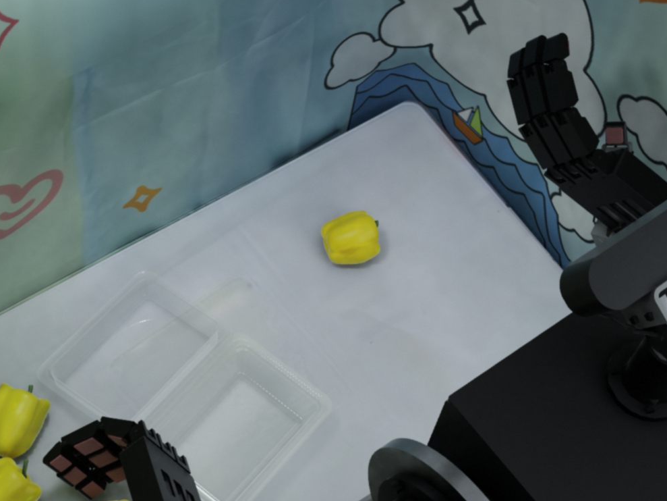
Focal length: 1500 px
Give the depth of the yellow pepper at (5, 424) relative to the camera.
1.93 m

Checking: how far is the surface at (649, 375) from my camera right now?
1.19 m

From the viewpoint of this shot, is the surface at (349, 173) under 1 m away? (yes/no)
No

